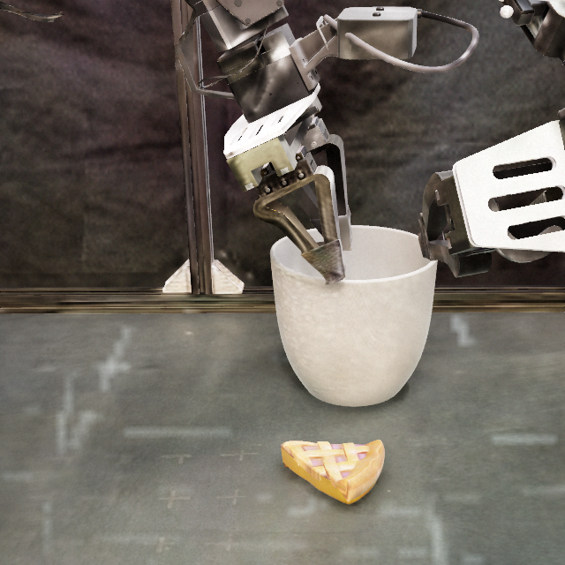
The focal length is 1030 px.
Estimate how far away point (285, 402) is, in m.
0.78
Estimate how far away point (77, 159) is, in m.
0.96
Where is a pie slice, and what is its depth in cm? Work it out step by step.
Position in the image: (316, 464)
Opposite edges: (295, 473), (381, 471)
Size in the image = √((381 - 295)² + (473 - 471)²) = 86 px
Physical size ≈ 5.8 cm
Depth = focal length · physical size / size in the image = 1030 · 5.8 / 86 = 69.5 cm
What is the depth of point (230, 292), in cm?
94.1
